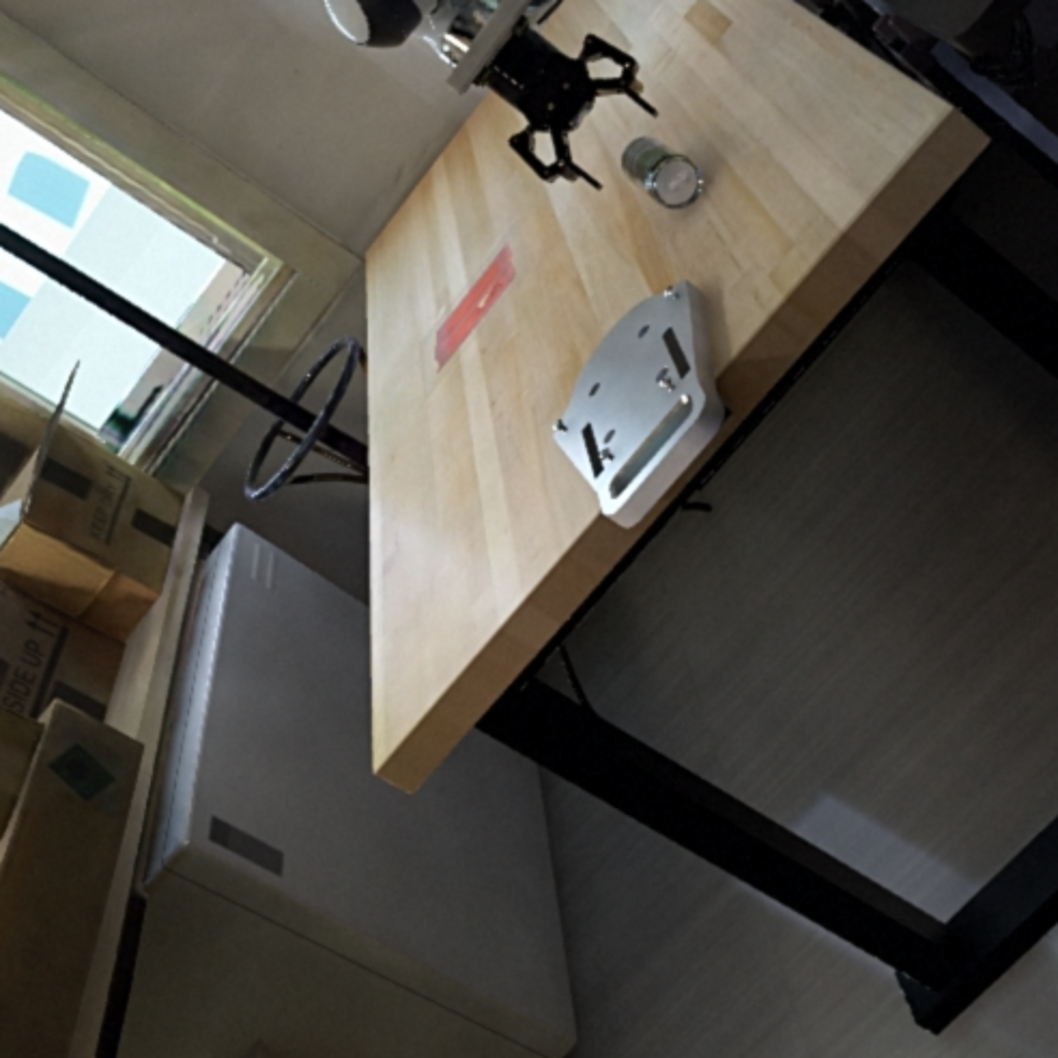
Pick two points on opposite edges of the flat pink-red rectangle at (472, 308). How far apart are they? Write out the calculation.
Physical size ~ 21.4 cm
Edges: (421, 372), (524, 243)
Apparent size = sqrt((524 - 421)**2 + (372 - 243)**2) = 165 px
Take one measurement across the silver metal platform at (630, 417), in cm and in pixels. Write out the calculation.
Physical size ~ 15.8 cm
Edges: (582, 473), (707, 331)
Apparent size = sqrt((707 - 582)**2 + (473 - 331)**2) = 189 px
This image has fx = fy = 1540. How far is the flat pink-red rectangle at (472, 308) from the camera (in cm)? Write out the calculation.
Distance = focal length * physical size / apparent size = 1540 * 21.4 / 165 = 199.7 cm
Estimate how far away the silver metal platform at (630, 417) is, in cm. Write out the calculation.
Distance = focal length * physical size / apparent size = 1540 * 15.8 / 189 = 128.7 cm
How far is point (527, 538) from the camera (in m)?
1.381
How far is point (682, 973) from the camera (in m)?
2.112
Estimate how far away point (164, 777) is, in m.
2.201
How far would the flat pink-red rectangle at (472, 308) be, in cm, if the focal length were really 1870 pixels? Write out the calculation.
Distance = focal length * physical size / apparent size = 1870 * 21.4 / 165 = 242.5 cm
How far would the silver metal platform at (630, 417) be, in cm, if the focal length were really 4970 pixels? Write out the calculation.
Distance = focal length * physical size / apparent size = 4970 * 15.8 / 189 = 415.5 cm
